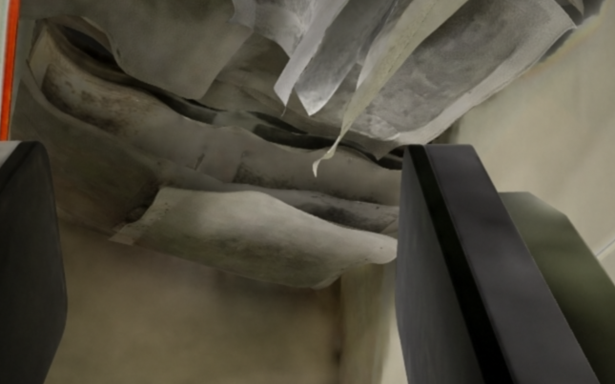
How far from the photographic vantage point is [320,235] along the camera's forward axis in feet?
0.767

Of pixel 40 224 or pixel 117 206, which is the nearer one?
pixel 40 224

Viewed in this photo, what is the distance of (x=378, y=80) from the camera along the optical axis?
4.76 inches

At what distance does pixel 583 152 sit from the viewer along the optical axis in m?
0.169

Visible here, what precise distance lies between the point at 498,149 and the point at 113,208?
117 millimetres

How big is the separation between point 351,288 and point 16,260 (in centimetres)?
22.2

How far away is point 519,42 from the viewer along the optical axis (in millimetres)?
184

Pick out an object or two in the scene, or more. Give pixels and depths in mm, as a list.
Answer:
- tea bag [296,235]: 234 mm

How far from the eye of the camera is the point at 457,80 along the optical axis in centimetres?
18.8

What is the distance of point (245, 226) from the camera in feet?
0.744

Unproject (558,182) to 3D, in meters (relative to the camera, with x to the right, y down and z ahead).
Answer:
(0.056, -0.002, 0.175)

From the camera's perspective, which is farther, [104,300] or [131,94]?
[104,300]

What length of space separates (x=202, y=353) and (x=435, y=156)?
201 millimetres

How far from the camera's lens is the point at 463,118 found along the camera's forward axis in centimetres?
23.0

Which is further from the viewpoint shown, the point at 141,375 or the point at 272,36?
the point at 141,375

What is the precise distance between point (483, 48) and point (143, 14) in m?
0.080

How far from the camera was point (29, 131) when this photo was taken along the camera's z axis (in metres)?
0.225

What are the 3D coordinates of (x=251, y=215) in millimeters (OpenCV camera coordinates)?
(-16, 7, 222)
